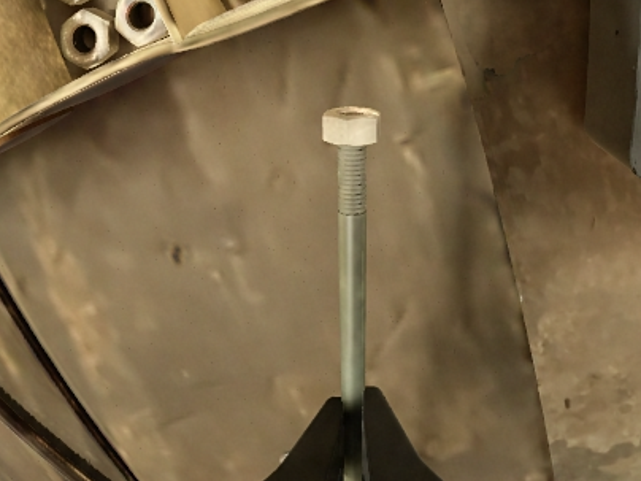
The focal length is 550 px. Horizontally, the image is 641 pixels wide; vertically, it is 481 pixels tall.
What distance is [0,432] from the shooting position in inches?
7.32

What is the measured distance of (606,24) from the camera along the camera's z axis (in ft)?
2.346

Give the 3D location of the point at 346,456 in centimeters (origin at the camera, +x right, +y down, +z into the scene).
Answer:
(0.5, 4.5, 11.1)

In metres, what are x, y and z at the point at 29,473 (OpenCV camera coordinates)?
(-0.122, 0.096, 0.195)

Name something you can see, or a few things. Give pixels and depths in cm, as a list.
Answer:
- long bolt (7,413): 17.2 cm

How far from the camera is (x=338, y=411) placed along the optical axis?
0.100m

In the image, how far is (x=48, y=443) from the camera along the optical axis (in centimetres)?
17.9

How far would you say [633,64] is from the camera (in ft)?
2.111

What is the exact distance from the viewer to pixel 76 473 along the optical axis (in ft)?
0.593

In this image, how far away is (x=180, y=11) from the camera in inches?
3.35

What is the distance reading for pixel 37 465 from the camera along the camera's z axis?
192 mm
